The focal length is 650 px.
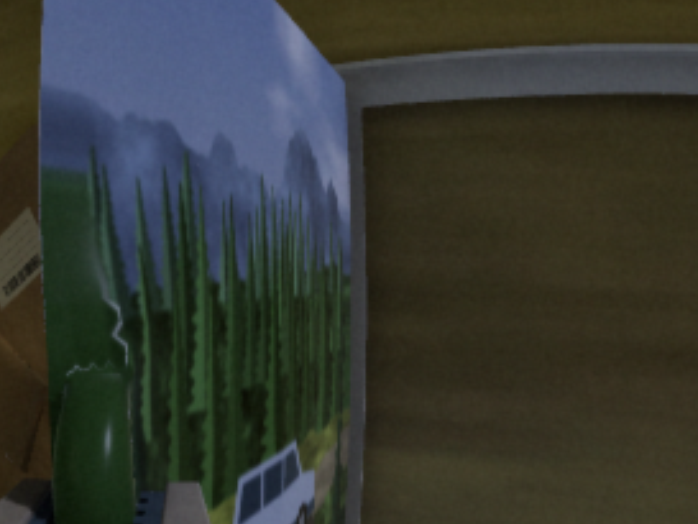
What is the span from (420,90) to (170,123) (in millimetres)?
130

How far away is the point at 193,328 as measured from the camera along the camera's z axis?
0.101m

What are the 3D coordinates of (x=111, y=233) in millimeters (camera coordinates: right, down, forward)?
(-31, -4, 81)

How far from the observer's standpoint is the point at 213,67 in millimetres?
113

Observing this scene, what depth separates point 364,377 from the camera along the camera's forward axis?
215 mm

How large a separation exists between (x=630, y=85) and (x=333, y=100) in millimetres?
97

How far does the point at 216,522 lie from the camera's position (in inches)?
4.32

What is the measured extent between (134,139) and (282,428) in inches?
3.13

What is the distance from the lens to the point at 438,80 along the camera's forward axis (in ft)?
0.691

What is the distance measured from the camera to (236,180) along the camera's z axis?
0.122 metres

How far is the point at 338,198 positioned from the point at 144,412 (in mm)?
130

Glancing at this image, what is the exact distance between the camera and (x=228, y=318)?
0.116m

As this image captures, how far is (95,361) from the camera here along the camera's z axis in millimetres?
72

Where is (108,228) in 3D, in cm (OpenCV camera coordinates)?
(-3.1, -0.5, 8.1)

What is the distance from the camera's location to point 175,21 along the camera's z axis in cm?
10.1

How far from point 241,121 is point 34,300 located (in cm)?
18.8

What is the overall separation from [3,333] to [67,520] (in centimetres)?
24.8

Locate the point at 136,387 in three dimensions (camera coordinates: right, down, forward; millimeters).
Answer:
(-27, 16, 77)
